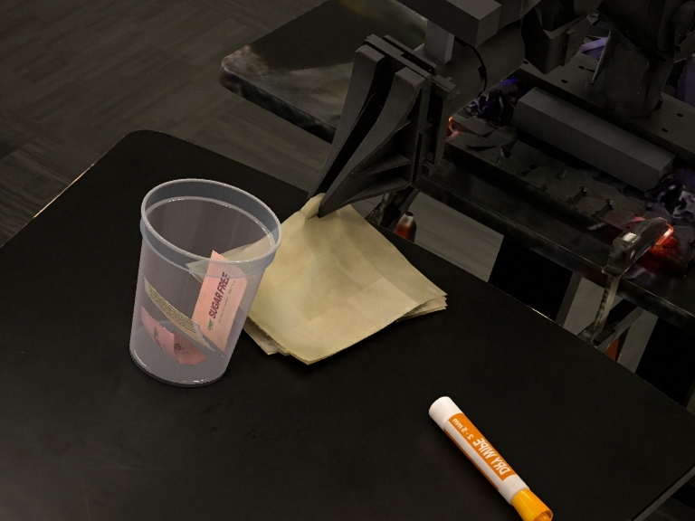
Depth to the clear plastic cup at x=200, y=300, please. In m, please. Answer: It's 1.23 m away.
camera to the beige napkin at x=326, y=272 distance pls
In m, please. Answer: Its depth is about 1.40 m.
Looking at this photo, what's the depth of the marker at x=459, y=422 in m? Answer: Estimated at 1.30 m.
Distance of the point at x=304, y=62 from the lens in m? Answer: It's 1.75 m away.
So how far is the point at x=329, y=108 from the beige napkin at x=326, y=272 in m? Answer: Just about 0.33 m.
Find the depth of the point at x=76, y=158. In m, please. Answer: It's about 3.34 m away.
